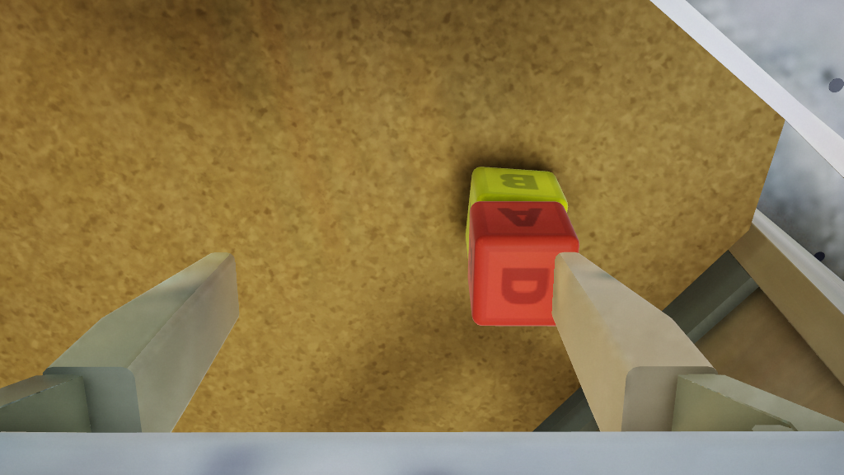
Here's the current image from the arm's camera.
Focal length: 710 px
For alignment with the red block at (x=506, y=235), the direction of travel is right.
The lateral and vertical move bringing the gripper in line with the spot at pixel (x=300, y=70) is 40 mm left and 46 mm up.
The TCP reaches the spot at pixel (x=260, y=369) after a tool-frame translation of 69 mm left, 93 mm down and 134 mm forward.
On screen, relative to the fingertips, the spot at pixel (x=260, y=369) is lower.
